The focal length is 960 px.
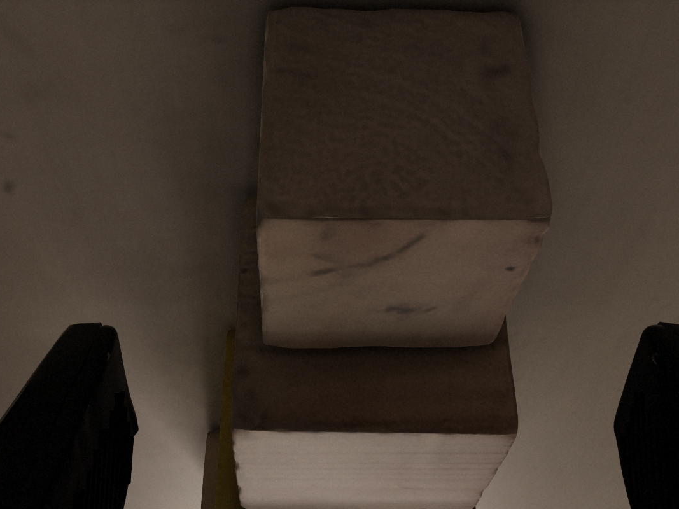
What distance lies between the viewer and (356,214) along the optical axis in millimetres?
127

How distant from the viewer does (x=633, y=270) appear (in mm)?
219

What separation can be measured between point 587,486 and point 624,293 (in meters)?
0.15

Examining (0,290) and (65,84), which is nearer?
(65,84)

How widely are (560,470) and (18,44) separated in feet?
0.84

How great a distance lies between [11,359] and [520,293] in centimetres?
13.7

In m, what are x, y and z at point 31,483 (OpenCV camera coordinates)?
(-0.032, 0.024, 0.100)

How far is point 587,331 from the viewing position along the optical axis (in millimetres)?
246

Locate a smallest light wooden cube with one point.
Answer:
(445,175)

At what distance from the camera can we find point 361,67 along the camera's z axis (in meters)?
0.14

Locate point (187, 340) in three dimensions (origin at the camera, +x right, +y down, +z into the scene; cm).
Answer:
(-4.0, 2.2, 24.9)

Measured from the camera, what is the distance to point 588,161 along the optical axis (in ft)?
0.60

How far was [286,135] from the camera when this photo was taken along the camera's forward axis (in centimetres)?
13.3

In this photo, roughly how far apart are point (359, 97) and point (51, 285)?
0.12 meters

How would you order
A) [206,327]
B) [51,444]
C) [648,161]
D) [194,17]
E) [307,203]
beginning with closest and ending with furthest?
[51,444] → [307,203] → [194,17] → [648,161] → [206,327]

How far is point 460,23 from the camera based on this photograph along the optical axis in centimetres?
14.6

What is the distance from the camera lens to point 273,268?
5.38 inches

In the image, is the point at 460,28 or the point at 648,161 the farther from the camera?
the point at 648,161
